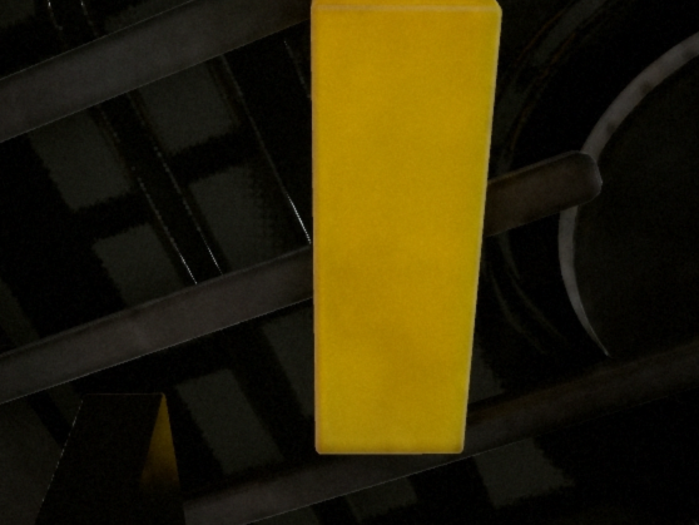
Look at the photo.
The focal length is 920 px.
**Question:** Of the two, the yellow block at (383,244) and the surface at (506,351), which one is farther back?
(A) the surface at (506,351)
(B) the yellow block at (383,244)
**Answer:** A

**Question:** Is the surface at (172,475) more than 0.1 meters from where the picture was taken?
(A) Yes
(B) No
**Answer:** B

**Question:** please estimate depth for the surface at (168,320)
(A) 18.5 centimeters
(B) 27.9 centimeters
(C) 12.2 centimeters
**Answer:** A

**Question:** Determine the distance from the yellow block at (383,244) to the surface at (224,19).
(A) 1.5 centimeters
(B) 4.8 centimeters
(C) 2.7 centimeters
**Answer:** B

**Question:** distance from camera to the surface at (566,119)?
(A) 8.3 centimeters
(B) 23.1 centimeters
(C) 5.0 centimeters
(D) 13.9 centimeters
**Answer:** B

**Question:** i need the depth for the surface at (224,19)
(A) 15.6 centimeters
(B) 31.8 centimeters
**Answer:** A

